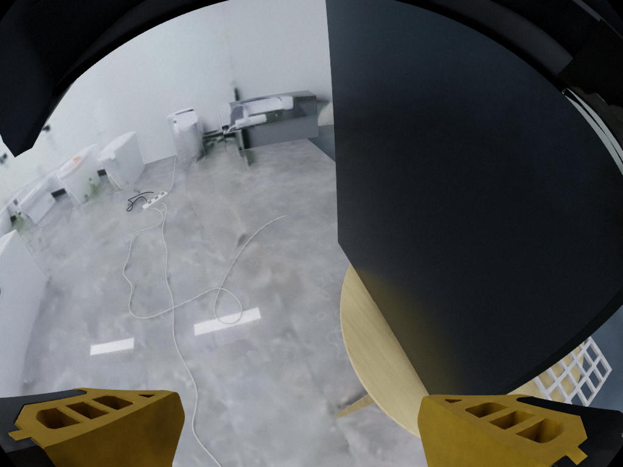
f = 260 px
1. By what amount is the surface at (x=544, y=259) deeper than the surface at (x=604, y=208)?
~4.5 cm
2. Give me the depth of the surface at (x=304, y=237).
~164.6 cm
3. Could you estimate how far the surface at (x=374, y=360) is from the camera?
~36.0 cm
